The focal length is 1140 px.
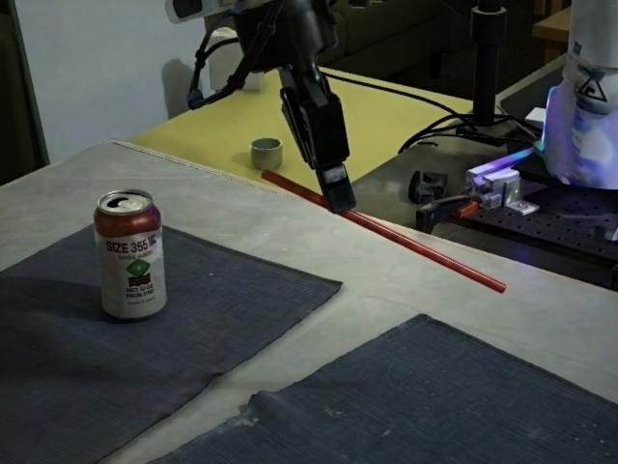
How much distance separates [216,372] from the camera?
1.050 meters

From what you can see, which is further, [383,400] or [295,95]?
[383,400]

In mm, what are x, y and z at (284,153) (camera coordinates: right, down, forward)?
(-49, -158, 2293)

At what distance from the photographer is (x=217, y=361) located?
107.8 centimetres

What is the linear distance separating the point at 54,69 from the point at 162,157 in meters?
1.067

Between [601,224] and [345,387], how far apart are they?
1.507 feet

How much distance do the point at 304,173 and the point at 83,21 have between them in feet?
2.292

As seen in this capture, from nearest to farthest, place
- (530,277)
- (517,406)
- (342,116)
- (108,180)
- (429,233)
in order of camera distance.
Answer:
1. (342,116)
2. (517,406)
3. (530,277)
4. (429,233)
5. (108,180)

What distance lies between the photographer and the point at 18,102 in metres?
2.463

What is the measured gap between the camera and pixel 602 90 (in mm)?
1292

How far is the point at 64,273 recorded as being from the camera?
1235mm

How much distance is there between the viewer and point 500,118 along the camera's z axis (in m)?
1.621

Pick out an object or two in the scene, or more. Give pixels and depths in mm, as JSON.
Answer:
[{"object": "cup", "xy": [261, 152], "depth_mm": 2193}]

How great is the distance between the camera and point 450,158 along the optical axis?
61.30 inches

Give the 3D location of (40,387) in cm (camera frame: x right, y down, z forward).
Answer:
(-24.7, 14.2, 104.3)

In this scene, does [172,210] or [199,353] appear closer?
[199,353]

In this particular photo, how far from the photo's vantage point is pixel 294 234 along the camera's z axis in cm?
131.5

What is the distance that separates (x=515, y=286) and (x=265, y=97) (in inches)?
57.62
